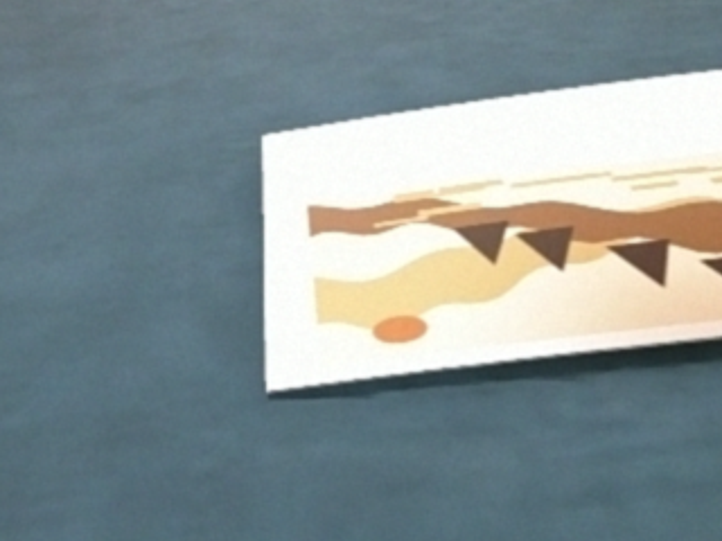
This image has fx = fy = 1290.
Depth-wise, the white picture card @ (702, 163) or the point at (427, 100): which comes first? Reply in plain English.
The white picture card @ (702, 163) is the nearer one.
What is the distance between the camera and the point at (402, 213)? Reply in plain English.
About 19.4 cm.
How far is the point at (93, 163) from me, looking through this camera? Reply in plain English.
Looks like 23.6 cm.
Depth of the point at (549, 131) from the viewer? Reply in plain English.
The depth is 21.6 cm.
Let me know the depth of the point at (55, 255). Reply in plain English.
Its depth is about 20.0 cm.
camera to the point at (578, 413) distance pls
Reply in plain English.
Around 14.8 cm.
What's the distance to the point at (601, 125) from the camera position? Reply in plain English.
It's 21.6 cm away.
